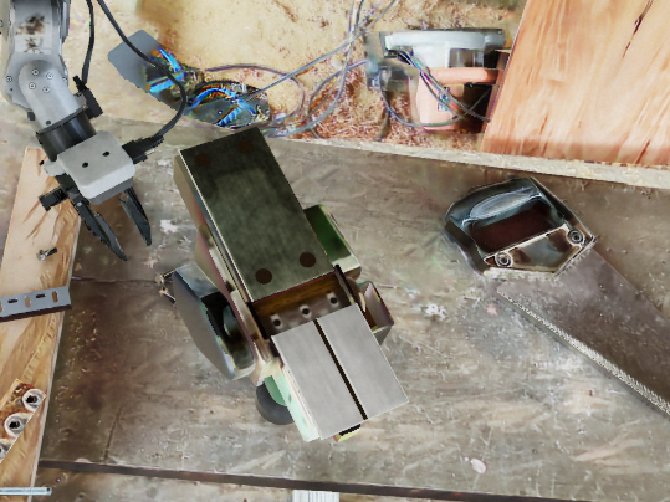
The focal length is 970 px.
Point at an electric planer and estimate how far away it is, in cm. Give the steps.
Location: (280, 256)
Edges: (187, 148), (355, 434)
Span in the image = √((355 - 187)² + (434 - 148)²) = 332 px
Actual span ≈ 28.1 cm
Distance = focal length · actual span / span in the image = 970 · 28.1 / 332 = 82.1 cm
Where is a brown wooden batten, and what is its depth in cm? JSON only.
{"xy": [16, 341], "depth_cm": 87.8}
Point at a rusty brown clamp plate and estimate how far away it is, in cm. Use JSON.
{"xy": [18, 409], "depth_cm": 84.4}
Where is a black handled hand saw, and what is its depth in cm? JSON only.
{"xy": [566, 256], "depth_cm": 100.1}
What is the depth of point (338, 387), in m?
0.75
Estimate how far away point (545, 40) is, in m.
1.87
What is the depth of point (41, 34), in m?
0.82
